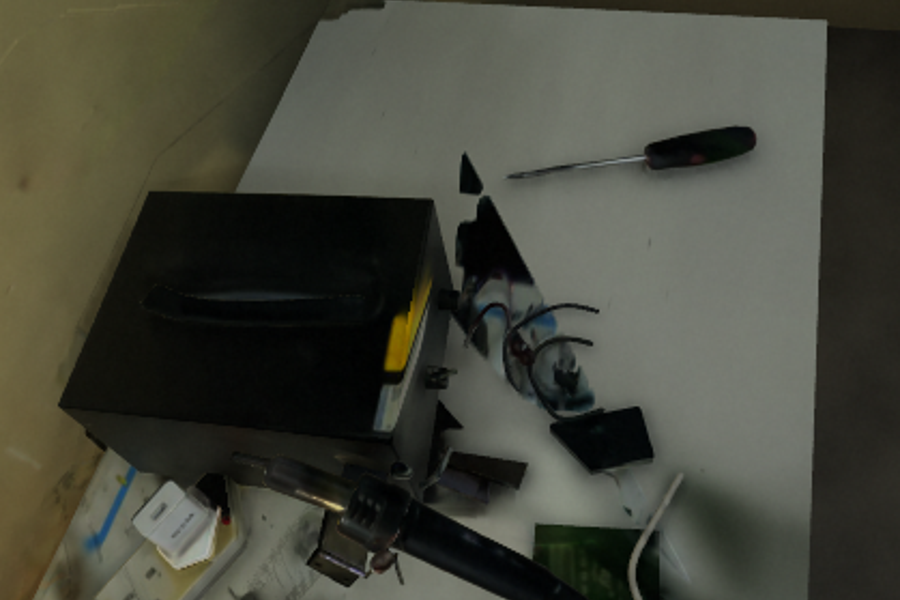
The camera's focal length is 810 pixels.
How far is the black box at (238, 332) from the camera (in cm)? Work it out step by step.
Actual span ≈ 27.1 cm
Edges: (94, 319), (444, 352)
Span in pixels = √((444 − 94)² + (352 − 319)²) = 352 px
Depth = focal length × actual span / span in pixels = 810 × 27.1 / 352 = 62.4 cm
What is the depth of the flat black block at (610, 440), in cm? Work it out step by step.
Actual span ≈ 6.3 cm
Edges: (567, 450), (648, 433)
Span in pixels = √((648 − 567)² + (450 − 433)²) = 83 px
Depth = focal length × actual span / span in pixels = 810 × 6.3 / 83 = 61.5 cm
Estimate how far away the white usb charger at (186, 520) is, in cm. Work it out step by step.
Actual span ≈ 5.3 cm
Edges: (158, 550), (209, 498)
Span in pixels = √((209 − 158)² + (550 − 498)²) = 73 px
Depth = focal length × actual span / span in pixels = 810 × 5.3 / 73 = 58.8 cm
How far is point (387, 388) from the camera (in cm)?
53.9
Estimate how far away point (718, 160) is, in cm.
74.9
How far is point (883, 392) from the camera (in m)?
1.364
